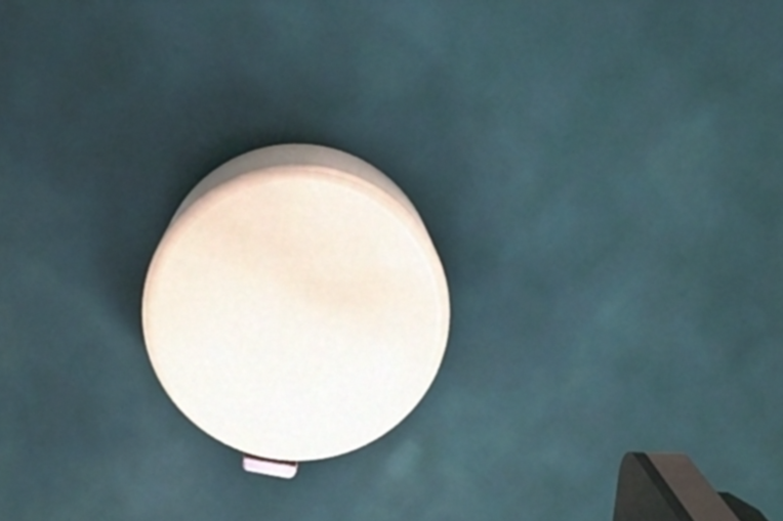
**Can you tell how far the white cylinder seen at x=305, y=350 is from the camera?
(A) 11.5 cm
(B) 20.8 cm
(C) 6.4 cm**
B

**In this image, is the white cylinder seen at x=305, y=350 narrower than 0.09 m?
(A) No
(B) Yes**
B

